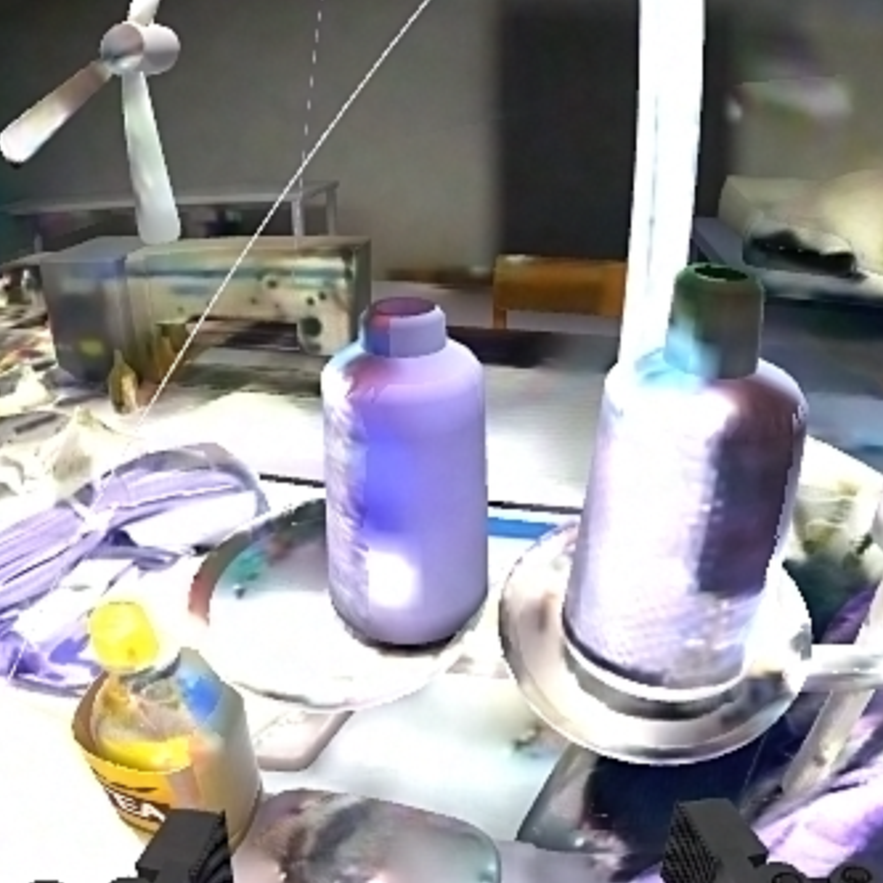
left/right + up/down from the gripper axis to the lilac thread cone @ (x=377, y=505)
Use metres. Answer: 0.018 m left, then 0.038 m up
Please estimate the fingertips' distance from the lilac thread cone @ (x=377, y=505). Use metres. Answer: 0.128 m
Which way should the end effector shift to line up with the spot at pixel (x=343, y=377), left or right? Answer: left
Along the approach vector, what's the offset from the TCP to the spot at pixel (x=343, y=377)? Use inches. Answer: 4.6 in
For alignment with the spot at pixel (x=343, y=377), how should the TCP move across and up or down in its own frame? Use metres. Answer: 0.029 m left, then 0.078 m up
